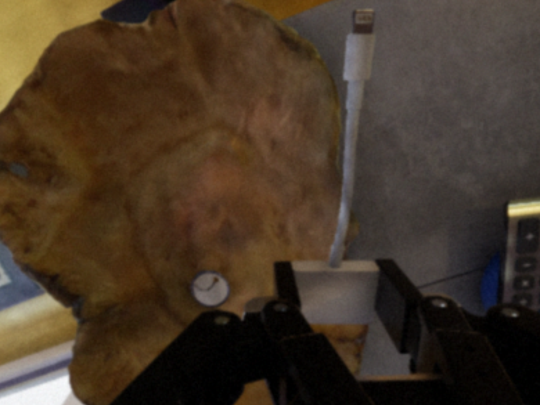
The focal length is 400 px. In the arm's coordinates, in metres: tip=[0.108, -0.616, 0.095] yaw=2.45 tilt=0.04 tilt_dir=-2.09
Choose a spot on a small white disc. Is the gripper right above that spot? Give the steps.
Small white disc: pixel (213, 297)
Going straight down, the gripper lands at: (300, 212)
Gap right in the image ≈ -0.066 m
Gap up in the image ≈ -0.070 m
Image right, in the arm's axes = (cos(yaw), sin(yaw)) = (cos(2.45), sin(2.45)) = (-0.770, 0.638)
Image up, in the arm's axes = (-sin(yaw), cos(yaw)) = (-0.638, -0.770)
Move = gap right × image right + gap up × image up = -0.066 × (-0.770, 0.638) + (-0.070) × (-0.638, -0.770) = (0.095, 0.012) m
Goal = tip + move = (0.108, -0.616) + (0.095, 0.012) = (0.203, -0.604) m
Distance to move = √(0.095² + 0.012²) = 0.096 m
Lined up (within 0.02 m)? 0.096 ≥ 0.02, so no
